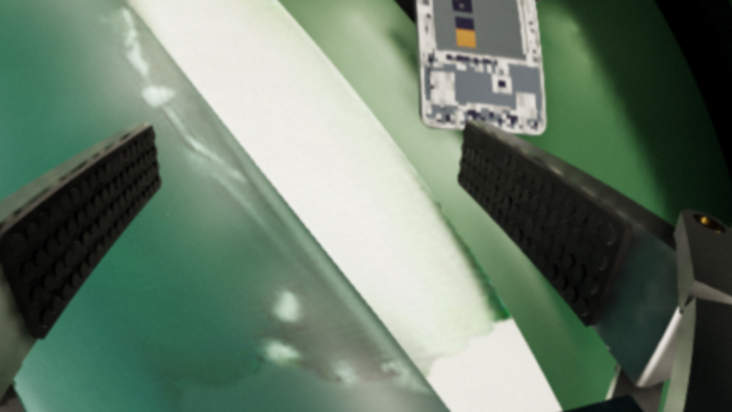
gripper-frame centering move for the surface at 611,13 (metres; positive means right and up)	(+0.237, +0.083)
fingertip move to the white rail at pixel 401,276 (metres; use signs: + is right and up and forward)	(+0.045, -0.076, +0.030)
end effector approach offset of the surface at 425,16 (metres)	0.096
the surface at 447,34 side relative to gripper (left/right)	right
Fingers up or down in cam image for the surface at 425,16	up
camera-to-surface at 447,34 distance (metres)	0.202
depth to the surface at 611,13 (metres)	0.225
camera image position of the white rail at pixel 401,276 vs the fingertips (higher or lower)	lower
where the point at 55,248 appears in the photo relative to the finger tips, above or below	below
